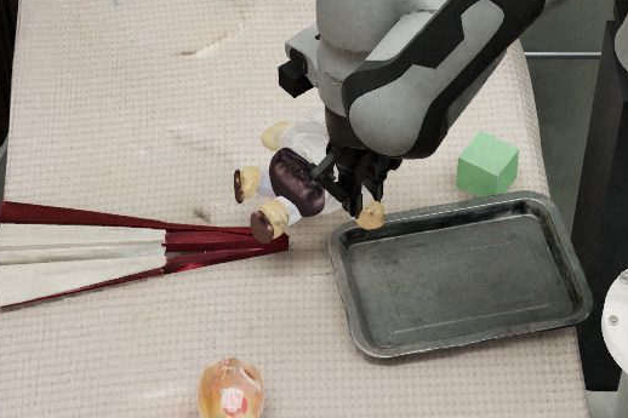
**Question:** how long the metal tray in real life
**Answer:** Approximately 0.8 feet

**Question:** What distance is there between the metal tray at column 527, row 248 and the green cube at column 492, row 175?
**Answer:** Approximately 0.3 feet

